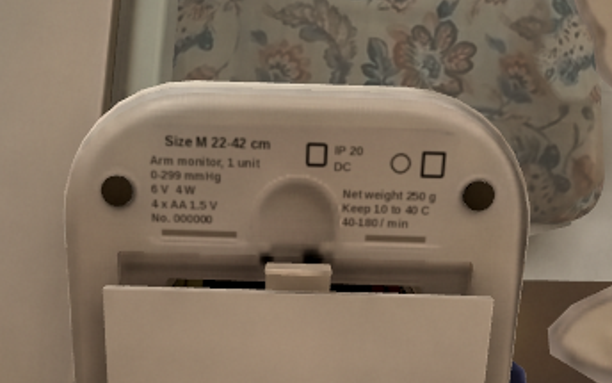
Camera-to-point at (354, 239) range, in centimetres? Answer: Close to 10.9 centimetres.
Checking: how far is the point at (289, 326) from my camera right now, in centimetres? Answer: Roughly 9.9 centimetres from the viewpoint.
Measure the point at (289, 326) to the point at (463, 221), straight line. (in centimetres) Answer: It comes to 4.1 centimetres.
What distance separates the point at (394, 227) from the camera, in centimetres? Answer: Looks like 10.9 centimetres.
